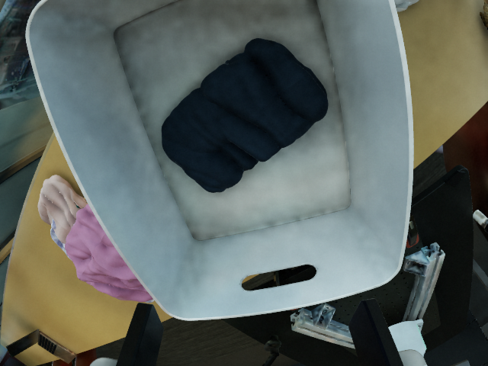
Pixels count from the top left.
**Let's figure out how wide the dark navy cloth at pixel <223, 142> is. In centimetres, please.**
12.1 centimeters or so.

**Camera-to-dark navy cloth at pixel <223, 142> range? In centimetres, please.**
Roughly 29.6 centimeters from the viewpoint.

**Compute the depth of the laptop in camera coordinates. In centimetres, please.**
Somewhere near 87.4 centimeters.

